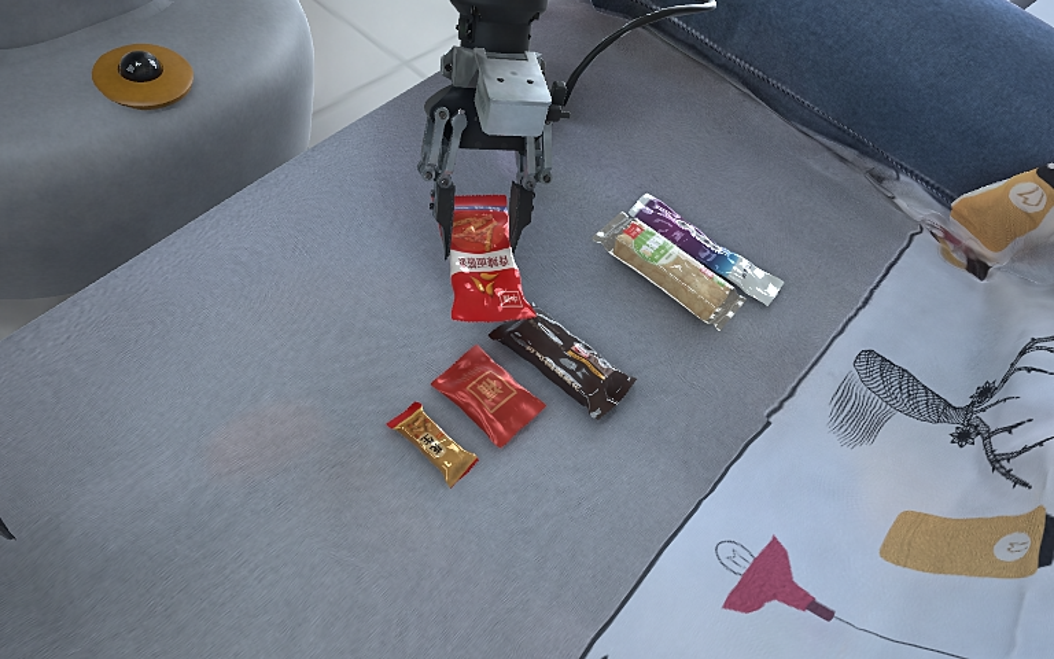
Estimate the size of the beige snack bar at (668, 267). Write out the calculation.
Actual span ≈ 14.4 cm
Edge pixels: (607, 223), (732, 314)
Apparent span = √((732 - 607)² + (314 - 223)²) = 155 px
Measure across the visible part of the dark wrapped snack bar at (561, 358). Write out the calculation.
Actual span ≈ 4.6 cm
Edge pixels: (546, 378), (578, 337)
Apparent span = √((578 - 546)² + (378 - 337)²) = 52 px
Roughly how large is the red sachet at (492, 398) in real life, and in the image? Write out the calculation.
Actual span ≈ 7.6 cm
Edge pixels: (455, 363), (522, 427)
Apparent span = √((522 - 455)² + (427 - 363)²) = 93 px
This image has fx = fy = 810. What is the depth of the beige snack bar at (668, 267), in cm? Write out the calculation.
Depth = focal length · actual span / apparent span = 810 · 14.4 / 155 = 75.3 cm
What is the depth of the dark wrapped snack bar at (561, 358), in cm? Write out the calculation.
Depth = focal length · actual span / apparent span = 810 · 4.6 / 52 = 71.7 cm
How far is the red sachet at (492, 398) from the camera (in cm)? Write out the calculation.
Depth = focal length · actual span / apparent span = 810 · 7.6 / 93 = 66.2 cm
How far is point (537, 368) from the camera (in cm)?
66.9
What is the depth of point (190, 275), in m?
0.653
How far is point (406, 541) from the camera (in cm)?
56.4
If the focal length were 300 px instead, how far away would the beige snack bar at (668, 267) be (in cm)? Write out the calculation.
Depth = focal length · actual span / apparent span = 300 · 14.4 / 155 = 27.9 cm
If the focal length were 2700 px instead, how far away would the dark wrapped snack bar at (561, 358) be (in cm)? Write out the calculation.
Depth = focal length · actual span / apparent span = 2700 · 4.6 / 52 = 238.8 cm
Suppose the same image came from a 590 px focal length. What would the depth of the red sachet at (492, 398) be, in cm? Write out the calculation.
Depth = focal length · actual span / apparent span = 590 · 7.6 / 93 = 48.2 cm
